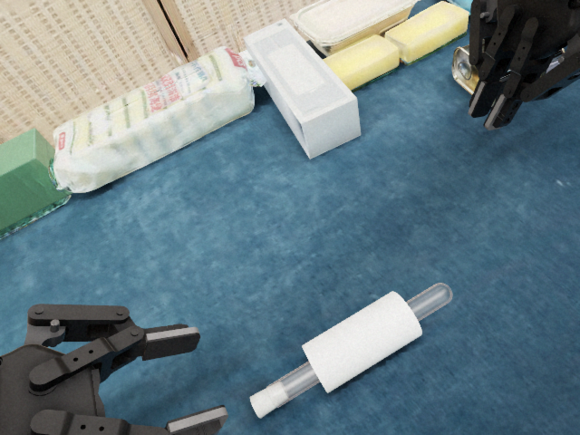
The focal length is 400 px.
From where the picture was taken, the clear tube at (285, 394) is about 0.348 metres away.
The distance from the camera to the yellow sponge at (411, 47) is 0.577 metres.
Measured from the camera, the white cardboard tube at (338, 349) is 0.335 metres away.
